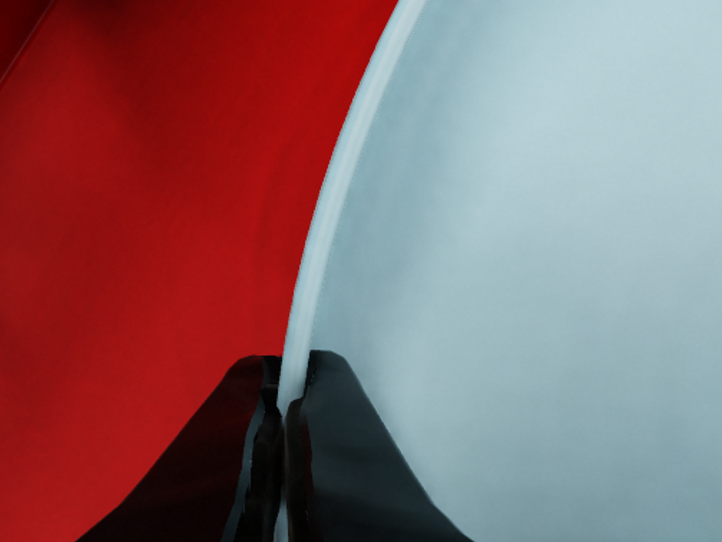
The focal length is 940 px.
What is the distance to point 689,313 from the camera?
11.7cm

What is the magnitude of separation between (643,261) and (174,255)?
4.10 inches

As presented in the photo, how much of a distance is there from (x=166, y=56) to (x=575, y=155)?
106 millimetres

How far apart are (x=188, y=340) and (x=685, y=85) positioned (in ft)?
0.375

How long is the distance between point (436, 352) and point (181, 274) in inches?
3.79

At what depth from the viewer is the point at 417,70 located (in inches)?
3.75

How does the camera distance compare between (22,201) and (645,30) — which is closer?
(645,30)

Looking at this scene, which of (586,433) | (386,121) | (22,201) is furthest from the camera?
(22,201)

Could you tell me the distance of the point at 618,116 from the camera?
0.351 ft

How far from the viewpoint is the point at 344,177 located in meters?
0.074

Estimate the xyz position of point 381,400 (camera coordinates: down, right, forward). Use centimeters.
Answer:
(1.4, 0.2, 10.3)

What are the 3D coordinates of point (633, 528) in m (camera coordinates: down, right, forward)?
(0.032, 0.034, 0.121)

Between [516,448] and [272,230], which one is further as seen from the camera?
[272,230]

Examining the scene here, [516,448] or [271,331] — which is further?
[271,331]

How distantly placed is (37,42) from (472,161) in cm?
11.1

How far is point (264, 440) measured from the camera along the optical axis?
7.0cm

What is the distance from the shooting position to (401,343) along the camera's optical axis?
0.337 ft

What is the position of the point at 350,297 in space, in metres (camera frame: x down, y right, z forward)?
(0.003, -0.001, 0.098)

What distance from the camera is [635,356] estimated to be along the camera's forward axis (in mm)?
115

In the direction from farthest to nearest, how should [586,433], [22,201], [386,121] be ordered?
1. [22,201]
2. [586,433]
3. [386,121]

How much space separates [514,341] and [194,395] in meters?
0.100

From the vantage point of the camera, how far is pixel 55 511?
0.603 ft

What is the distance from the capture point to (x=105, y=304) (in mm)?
185
